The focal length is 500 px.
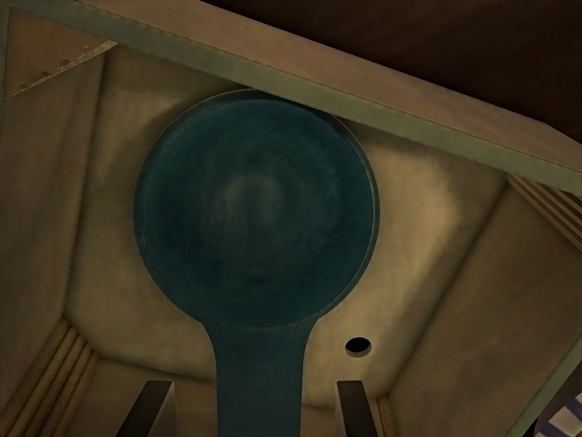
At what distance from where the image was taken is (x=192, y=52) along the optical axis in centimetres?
8.2

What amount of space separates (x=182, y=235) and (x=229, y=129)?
0.107 ft

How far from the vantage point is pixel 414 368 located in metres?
0.179

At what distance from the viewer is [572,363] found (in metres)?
0.114

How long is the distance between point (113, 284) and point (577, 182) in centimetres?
13.9

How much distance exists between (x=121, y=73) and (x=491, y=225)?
0.391 ft

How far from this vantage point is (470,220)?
160 mm

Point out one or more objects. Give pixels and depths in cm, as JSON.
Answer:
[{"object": "teal utensil", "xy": [298, 194], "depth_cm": 14.9}]

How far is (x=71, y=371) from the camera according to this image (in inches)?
6.56

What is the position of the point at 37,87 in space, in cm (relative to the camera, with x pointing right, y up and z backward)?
(-4.9, 2.5, -9.7)

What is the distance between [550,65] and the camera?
0.144m

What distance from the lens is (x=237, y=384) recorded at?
0.126 metres

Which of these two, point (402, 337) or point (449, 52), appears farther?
point (402, 337)

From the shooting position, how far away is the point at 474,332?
0.491 ft

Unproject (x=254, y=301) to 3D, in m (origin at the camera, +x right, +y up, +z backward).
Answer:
(-0.010, -0.023, -0.139)

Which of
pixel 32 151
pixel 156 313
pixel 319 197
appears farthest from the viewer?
pixel 156 313

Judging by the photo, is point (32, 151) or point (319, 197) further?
point (319, 197)

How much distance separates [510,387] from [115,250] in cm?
12.3
